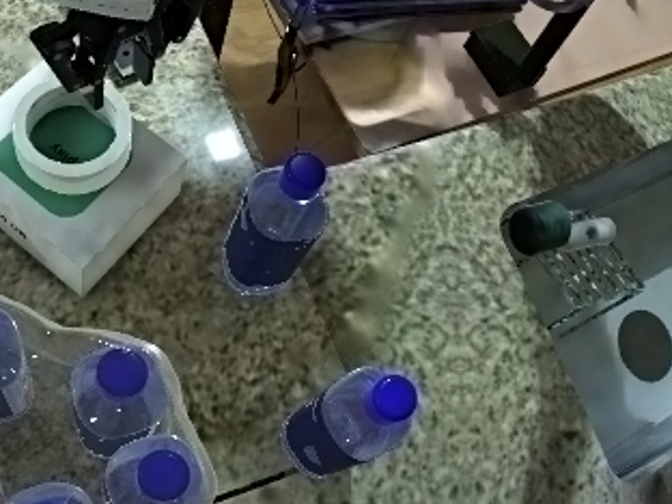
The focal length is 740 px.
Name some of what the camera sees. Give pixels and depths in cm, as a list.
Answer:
- water bottle pack (14,438): 37.6 cm

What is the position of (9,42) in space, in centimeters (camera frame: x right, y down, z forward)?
(-32.9, -21.3, 67.7)

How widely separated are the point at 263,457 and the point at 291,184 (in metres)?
0.24

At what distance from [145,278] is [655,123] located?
26.85 inches

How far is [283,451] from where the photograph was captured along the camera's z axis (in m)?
0.60

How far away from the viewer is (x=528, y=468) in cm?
66.7

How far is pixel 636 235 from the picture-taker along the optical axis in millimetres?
1114

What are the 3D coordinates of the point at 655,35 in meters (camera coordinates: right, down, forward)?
(0.516, -0.317, 1.062)

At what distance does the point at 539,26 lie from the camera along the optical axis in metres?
0.98

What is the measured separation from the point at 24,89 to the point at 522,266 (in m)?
0.71

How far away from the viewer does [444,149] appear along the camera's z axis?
78.3 centimetres

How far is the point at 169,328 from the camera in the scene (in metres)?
0.62

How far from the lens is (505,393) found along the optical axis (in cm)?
69.0

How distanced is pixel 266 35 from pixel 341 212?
1.28 metres

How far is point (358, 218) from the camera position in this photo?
2.350 ft
